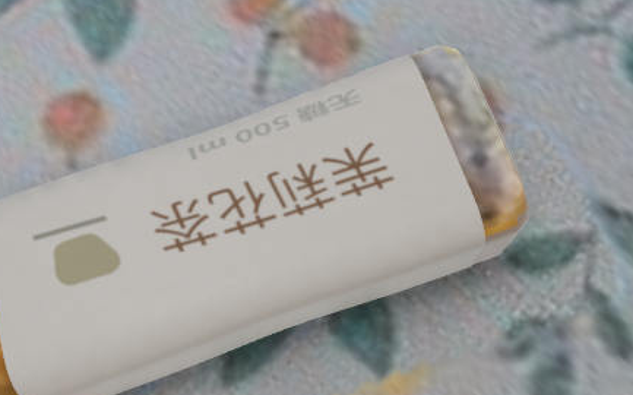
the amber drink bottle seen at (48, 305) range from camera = 7.6 inches.
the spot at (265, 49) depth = 10.4 inches.
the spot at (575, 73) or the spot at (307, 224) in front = The spot at (307, 224).
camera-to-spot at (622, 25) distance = 10.1 inches.
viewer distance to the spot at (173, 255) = 7.7 inches.
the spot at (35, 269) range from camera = 7.7 inches.
